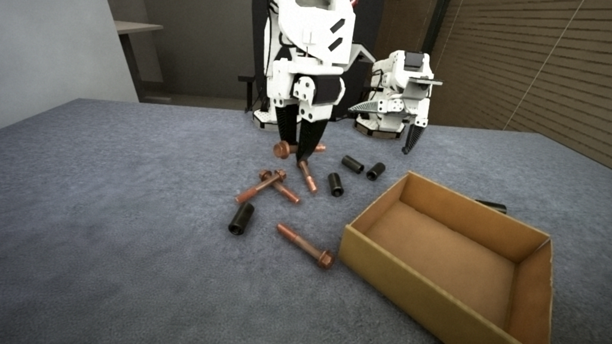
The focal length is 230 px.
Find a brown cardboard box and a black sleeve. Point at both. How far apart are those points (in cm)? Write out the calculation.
Brown cardboard box: at (461, 242), depth ≈ 27.5 cm
Black sleeve: at (242, 218), depth ≈ 25.5 cm
Gap in the image plane ≈ 25.5 cm
Depth gap = 27.5 - 25.5 = 2.0 cm
Straight-line distance = √(gap in the image plane² + depth gap²) = √(25.5² + 2.0²) = 25.6 cm
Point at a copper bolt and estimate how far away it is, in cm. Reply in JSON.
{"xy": [281, 148], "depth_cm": 23.7}
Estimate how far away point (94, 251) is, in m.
0.225
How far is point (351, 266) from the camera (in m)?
0.230
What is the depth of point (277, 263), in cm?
23.3
